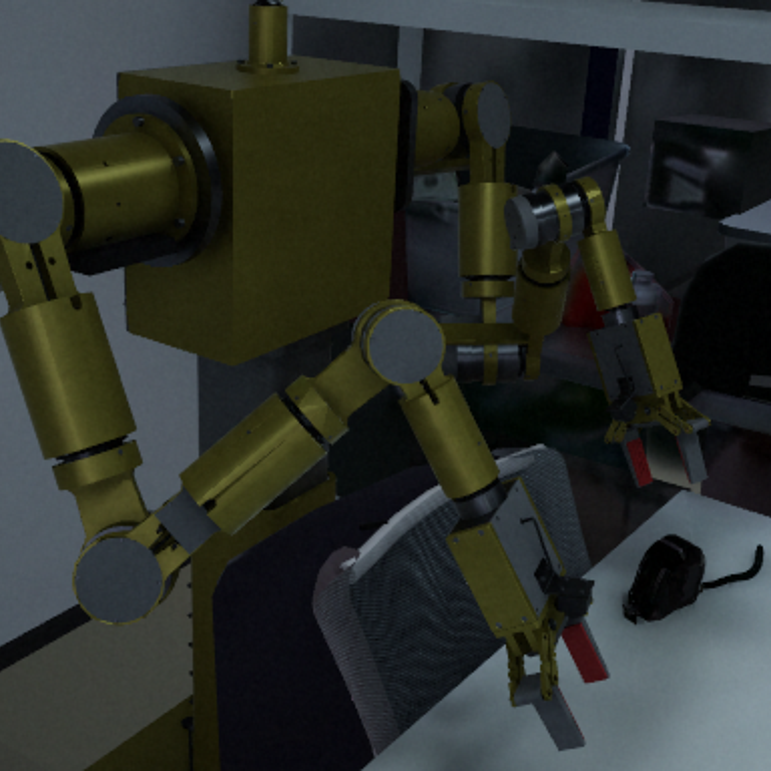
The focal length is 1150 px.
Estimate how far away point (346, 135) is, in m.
1.30
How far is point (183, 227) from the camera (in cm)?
115.4
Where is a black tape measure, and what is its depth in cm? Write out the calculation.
Pixel: (667, 587)
Endpoints: (671, 534), (699, 594)
Span in pixels = √((699 - 671)² + (594 - 534)²) = 66 px
Real span ≈ 8.2 cm
Depth = focal length · real span / span in pixels = 1150 · 8.2 / 66 = 142.9 cm
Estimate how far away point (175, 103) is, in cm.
114.0
